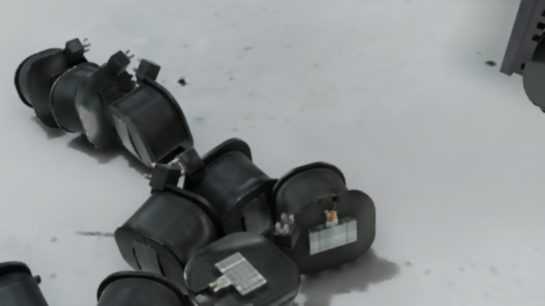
- distance from camera to pixel x=31, y=179: 31.5 centimetres.
- camera range to pixel x=192, y=8: 42.9 centimetres.
- pixel x=75, y=266 distance to camera: 27.4 centimetres.
- camera-to-pixel x=187, y=253 distance: 24.4 centimetres.
- greater camera distance (pixel x=53, y=131, pixel x=398, y=242): Pixel x=53, y=131.
- pixel x=440, y=60 distance from viewpoint: 36.8 centimetres.
